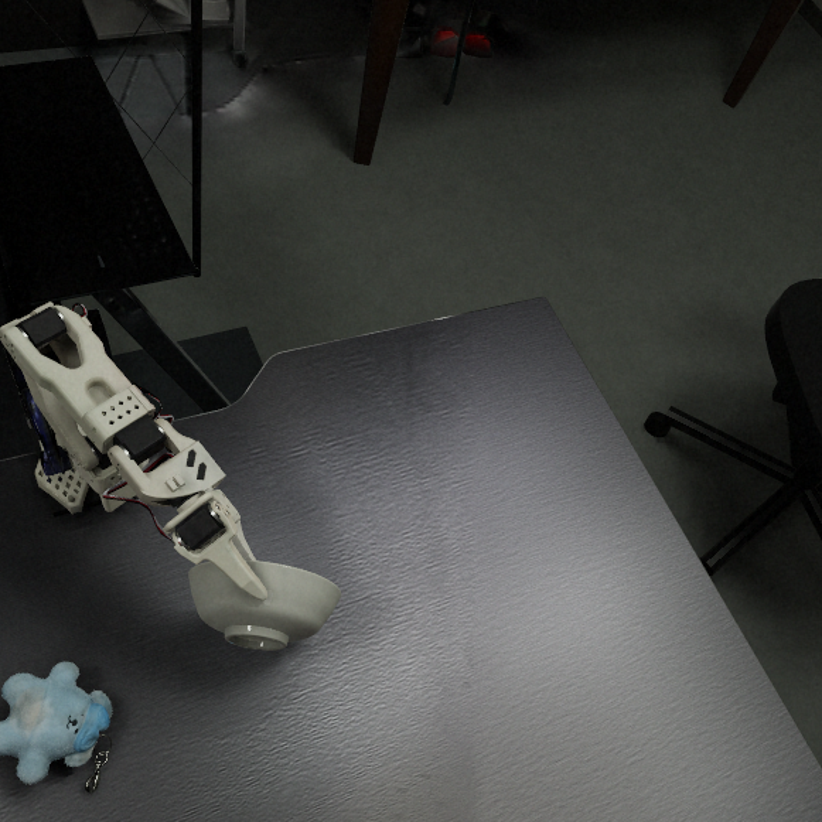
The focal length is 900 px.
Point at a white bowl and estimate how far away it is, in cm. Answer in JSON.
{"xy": [309, 604], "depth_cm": 77.5}
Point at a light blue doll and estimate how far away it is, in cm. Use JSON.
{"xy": [55, 720], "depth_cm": 75.4}
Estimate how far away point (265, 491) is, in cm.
96.1
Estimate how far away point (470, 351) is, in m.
1.12
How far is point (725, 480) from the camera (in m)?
2.01
